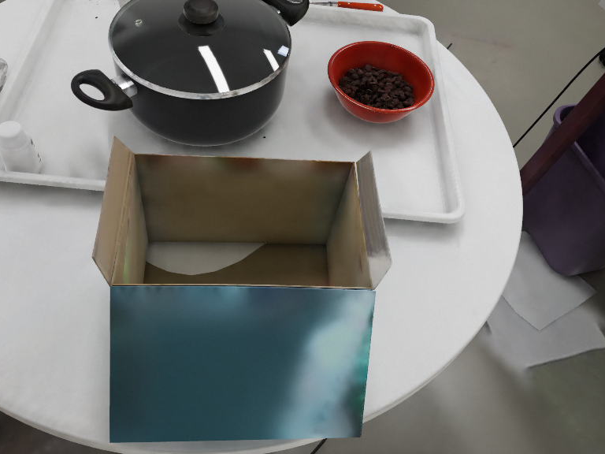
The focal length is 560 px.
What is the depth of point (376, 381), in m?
0.632
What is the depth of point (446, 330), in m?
0.678
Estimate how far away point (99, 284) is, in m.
0.664
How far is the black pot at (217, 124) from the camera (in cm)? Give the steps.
Actual size ~ 26.5 cm
Opposite edges: (81, 101), (281, 102)
Size in the image = sqrt((281 - 81)**2 + (102 - 101)**2) = 200 px
Depth = focal length * actual size / size in the image = 560 * 26.5 / 200 = 74.2 cm
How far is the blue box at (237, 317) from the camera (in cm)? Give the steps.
Actual size ~ 28.2 cm
Opposite edges: (231, 440), (247, 156)
Size in the image = sqrt((247 - 231)**2 + (440 - 156)**2) = 284 px
Depth = focal length * actual size / size in the image = 560 * 28.2 / 284 = 55.6 cm
